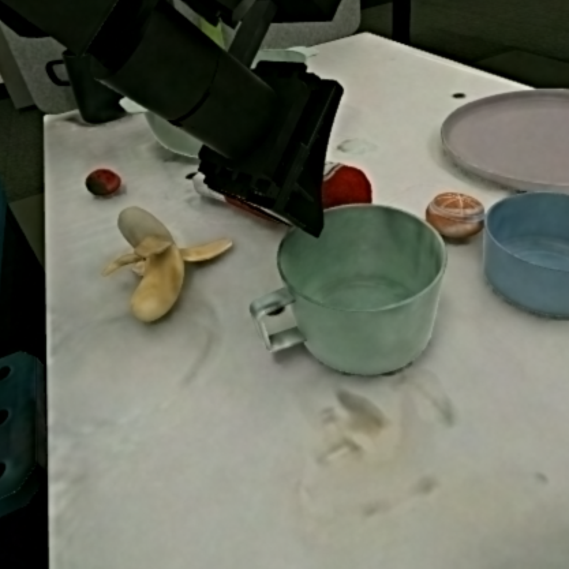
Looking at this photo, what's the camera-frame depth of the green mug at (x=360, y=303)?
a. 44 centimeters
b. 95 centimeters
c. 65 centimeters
a

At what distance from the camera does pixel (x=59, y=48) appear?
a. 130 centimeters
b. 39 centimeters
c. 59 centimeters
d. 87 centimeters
d

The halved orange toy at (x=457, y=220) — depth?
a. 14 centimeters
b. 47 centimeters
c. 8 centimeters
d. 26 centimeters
b

